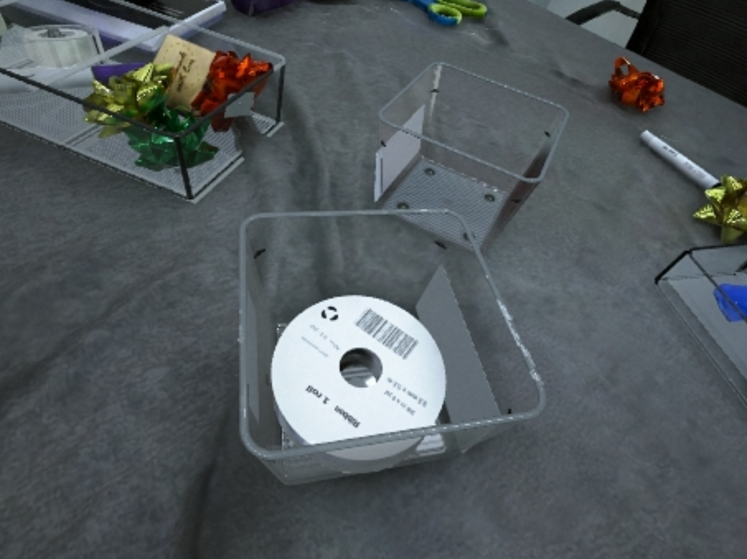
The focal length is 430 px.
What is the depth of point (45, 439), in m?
0.185
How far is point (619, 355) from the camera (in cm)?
25.9
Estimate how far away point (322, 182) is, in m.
0.319
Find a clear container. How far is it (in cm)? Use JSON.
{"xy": [467, 320], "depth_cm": 19.2}
